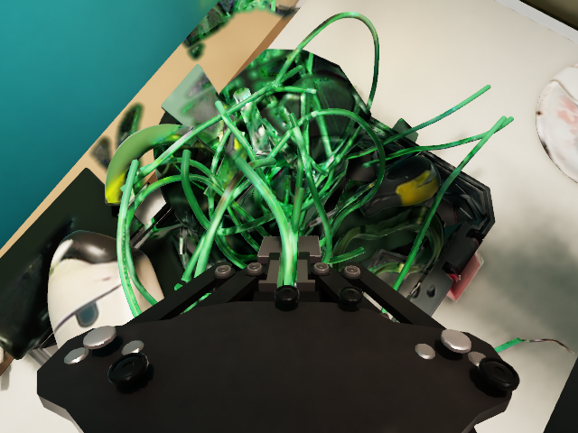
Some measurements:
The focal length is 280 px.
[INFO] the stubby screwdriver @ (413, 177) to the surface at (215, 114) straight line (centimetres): 14.6
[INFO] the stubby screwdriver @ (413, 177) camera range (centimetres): 18.9
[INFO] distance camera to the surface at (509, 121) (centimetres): 19.2
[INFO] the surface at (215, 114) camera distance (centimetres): 20.6
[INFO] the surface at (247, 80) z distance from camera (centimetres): 20.5
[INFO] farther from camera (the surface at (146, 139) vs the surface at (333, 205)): surface at (333, 205)
